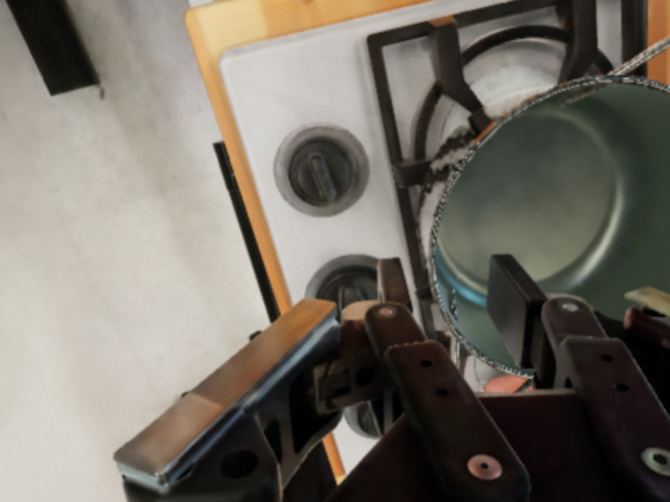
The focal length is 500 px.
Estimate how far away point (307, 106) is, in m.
0.254
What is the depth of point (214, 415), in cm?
8.3
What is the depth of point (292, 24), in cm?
25.3
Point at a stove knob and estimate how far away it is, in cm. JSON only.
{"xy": [314, 178], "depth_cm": 25.3}
